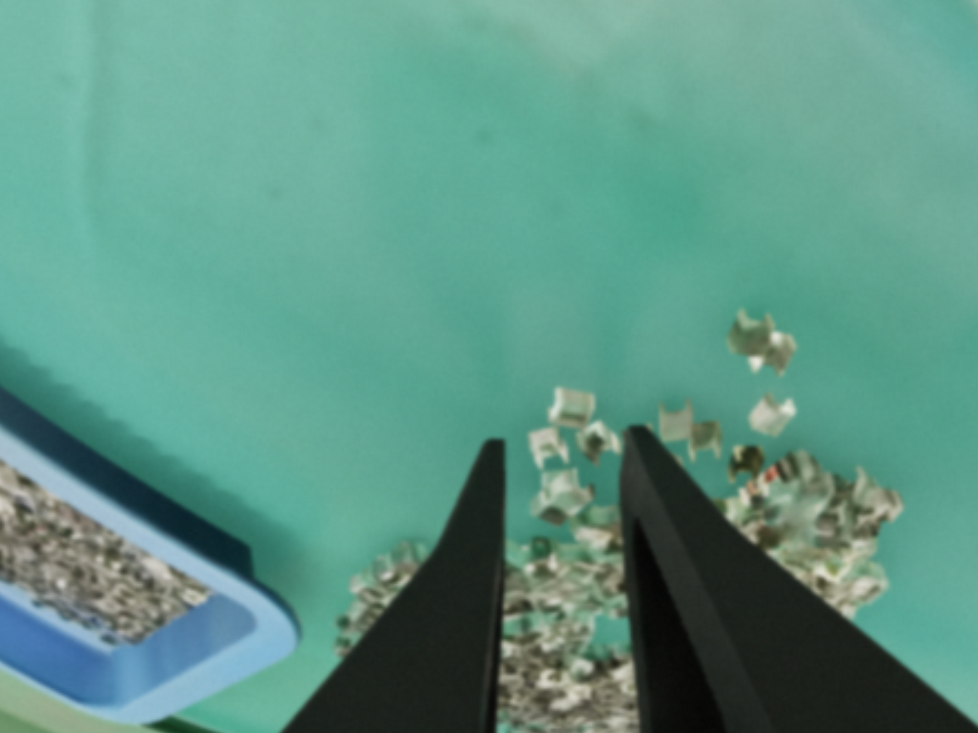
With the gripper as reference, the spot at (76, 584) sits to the left.
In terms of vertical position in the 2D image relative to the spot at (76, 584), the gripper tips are further up.
